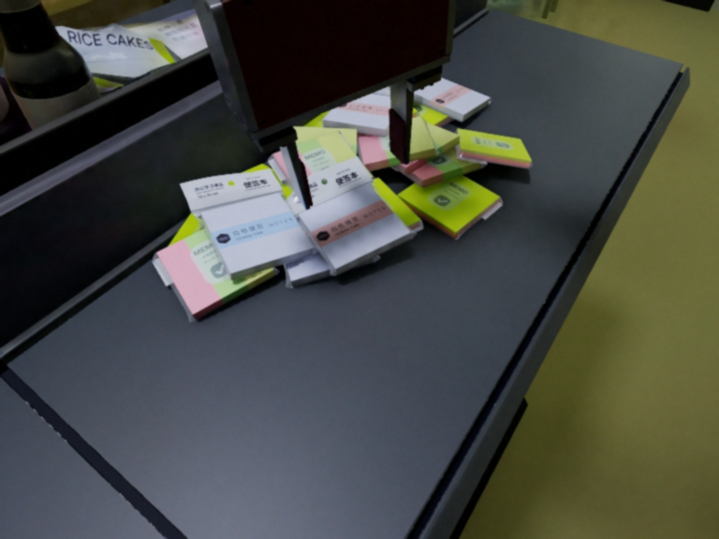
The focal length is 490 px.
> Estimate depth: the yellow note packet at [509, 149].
21.5 in
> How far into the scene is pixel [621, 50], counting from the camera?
30.4 in
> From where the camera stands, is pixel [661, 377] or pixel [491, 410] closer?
pixel [491, 410]
